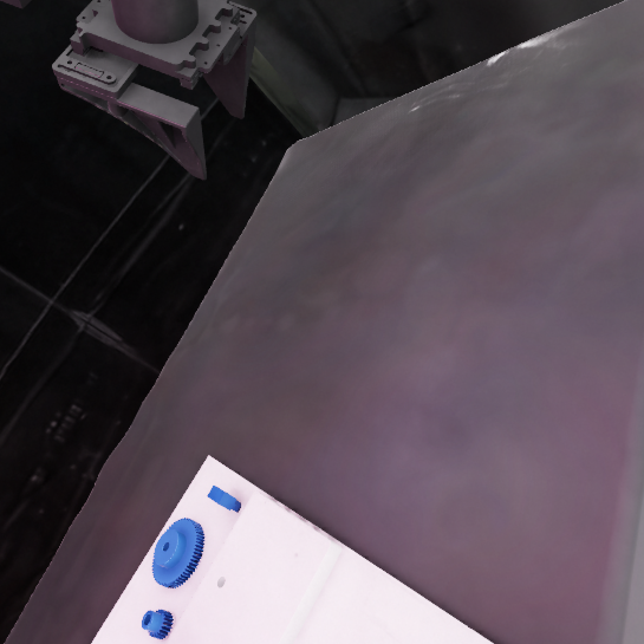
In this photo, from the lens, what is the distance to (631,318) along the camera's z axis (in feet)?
1.20

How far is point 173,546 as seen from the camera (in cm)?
46.8

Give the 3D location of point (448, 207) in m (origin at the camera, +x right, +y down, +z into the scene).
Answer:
(0.132, -0.121, 0.563)

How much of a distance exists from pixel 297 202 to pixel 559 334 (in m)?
0.50

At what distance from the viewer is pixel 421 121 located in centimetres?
71.0

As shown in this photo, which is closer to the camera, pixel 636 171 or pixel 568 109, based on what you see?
pixel 636 171

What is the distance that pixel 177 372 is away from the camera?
0.72 meters

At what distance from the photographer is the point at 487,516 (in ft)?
1.13

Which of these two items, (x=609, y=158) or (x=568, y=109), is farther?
(x=568, y=109)

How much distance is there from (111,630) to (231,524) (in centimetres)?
16.3

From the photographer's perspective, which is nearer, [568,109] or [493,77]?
[568,109]

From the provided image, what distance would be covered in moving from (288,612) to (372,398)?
18.4 centimetres

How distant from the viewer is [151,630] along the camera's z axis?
1.412 ft

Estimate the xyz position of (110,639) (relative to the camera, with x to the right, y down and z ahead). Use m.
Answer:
(-0.201, 0.302, 0.476)

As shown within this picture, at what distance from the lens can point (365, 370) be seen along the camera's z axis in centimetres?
49.2

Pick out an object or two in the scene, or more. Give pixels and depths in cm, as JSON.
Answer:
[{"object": "large blue gear", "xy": [181, 548], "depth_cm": 46.9}]

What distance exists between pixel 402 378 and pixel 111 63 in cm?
33.2

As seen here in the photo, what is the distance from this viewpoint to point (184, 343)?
75.7cm
